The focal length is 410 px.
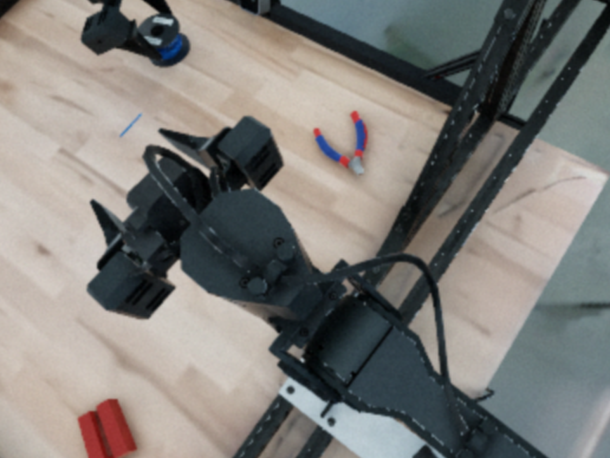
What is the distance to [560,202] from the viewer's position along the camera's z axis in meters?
0.478

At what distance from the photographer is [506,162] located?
1.626ft

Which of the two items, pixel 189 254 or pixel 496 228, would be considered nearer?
pixel 189 254

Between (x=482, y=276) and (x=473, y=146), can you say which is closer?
(x=482, y=276)

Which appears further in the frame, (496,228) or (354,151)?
(354,151)

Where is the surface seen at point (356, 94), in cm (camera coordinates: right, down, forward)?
(7.9, -19.2, 60.0)

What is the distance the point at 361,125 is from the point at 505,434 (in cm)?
42.6

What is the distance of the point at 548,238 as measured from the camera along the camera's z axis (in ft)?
1.522

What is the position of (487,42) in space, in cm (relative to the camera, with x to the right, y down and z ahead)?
(16.7, -16.6, 36.6)

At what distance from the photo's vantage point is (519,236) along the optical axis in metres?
0.472

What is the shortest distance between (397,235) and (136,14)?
2.011 ft

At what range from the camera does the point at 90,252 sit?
58.3 centimetres

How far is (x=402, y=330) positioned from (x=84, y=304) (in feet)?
1.503

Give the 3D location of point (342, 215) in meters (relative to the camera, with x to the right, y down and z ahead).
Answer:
(0.053, -0.016, 0.529)

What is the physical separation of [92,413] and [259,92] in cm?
48.0

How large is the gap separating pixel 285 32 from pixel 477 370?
56.9 centimetres

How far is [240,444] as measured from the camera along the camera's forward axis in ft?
1.460

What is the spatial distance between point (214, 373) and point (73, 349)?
191 millimetres

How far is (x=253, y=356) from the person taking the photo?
1.578 feet

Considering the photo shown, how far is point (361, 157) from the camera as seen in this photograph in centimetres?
54.7

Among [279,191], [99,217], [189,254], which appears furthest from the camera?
[279,191]

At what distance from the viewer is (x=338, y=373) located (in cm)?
25.8

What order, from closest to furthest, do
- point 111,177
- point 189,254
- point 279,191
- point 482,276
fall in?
point 189,254 → point 482,276 → point 279,191 → point 111,177
